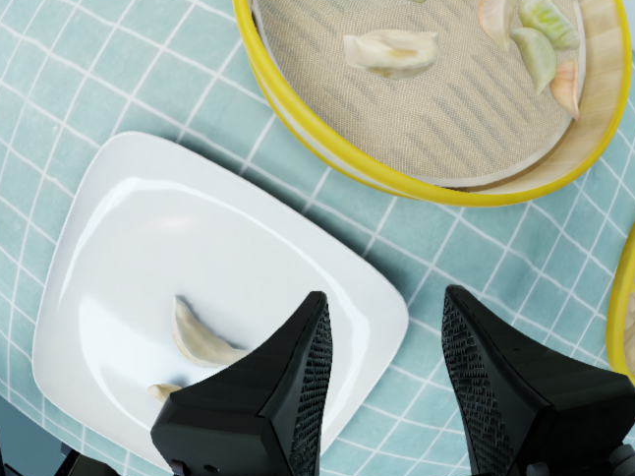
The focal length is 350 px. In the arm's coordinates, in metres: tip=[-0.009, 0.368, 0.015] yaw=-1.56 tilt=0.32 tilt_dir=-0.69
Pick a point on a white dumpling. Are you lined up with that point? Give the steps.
White dumpling: at (385, 45)
Where the gripper would land: (345, 254)
Gap right in the image ≈ 0.022 m
Gap up in the image ≈ 0.115 m
Image right, in the arm's axes = (cos(yaw), sin(yaw)) = (cos(-1.56), sin(-1.56)) = (0.011, -1.000)
Image up, in the arm's axes = (-sin(yaw), cos(yaw)) = (1.000, 0.011)
Move = gap right × image right + gap up × image up = 0.022 × (0.011, -1.000) + 0.115 × (1.000, 0.011) = (0.115, -0.021) m
Goal = tip + move = (-0.009, 0.368) + (0.115, -0.021) = (0.106, 0.347) m
Length of the move = √(0.115² + (-0.021)²) = 0.117 m
Lined up (within 0.02 m)? 0.117 ≥ 0.02, so no
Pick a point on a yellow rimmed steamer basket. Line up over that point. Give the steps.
Yellow rimmed steamer basket: at (564, 164)
Where the gripper would land: (345, 254)
Gap right in the image ≈ 0.135 m
Gap up in the image ≈ 0.052 m
Image right, in the arm's axes = (cos(yaw), sin(yaw)) = (cos(-1.56), sin(-1.56)) = (0.011, -1.000)
Image up, in the arm's axes = (-sin(yaw), cos(yaw)) = (1.000, 0.011)
Move = gap right × image right + gap up × image up = 0.135 × (0.011, -1.000) + 0.052 × (1.000, 0.011) = (0.053, -0.134) m
Goal = tip + move = (-0.009, 0.368) + (0.053, -0.134) = (0.044, 0.234) m
Length of the move = √(0.053² + (-0.134)²) = 0.144 m
Lined up already (within 0.02 m)? 0.144 ≥ 0.02, so no
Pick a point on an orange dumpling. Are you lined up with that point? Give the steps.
Orange dumpling: at (563, 89)
Where the gripper would land: (345, 254)
Gap right in the image ≈ 0.149 m
Gap up in the image ≈ 0.104 m
Image right, in the arm's axes = (cos(yaw), sin(yaw)) = (cos(-1.56), sin(-1.56)) = (0.011, -1.000)
Image up, in the arm's axes = (-sin(yaw), cos(yaw)) = (1.000, 0.011)
Move = gap right × image right + gap up × image up = 0.149 × (0.011, -1.000) + 0.104 × (1.000, 0.011) = (0.106, -0.148) m
Goal = tip + move = (-0.009, 0.368) + (0.106, -0.148) = (0.097, 0.220) m
Length of the move = √(0.106² + (-0.148)²) = 0.182 m
Lined up (within 0.02 m)? 0.182 ≥ 0.02, so no
